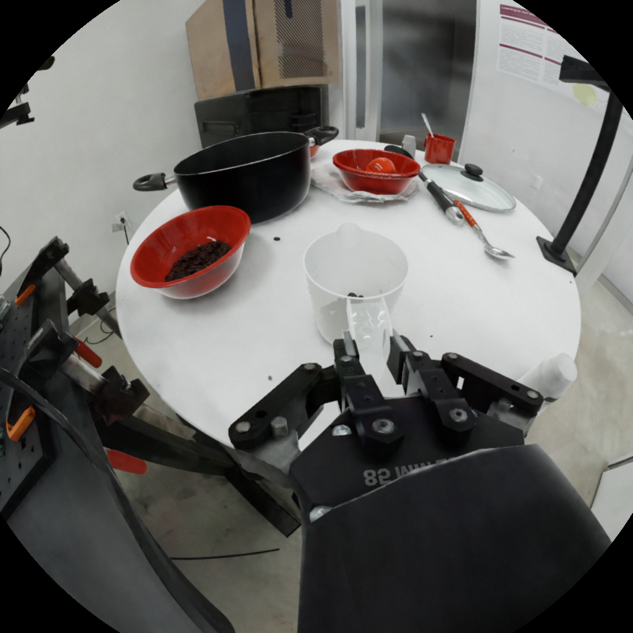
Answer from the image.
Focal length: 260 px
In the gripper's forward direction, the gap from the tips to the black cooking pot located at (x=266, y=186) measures eight inches.
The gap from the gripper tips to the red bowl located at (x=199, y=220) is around twelve inches.
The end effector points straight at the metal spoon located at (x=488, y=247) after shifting nine inches to the right and three inches up.
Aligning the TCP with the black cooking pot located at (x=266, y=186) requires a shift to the left.
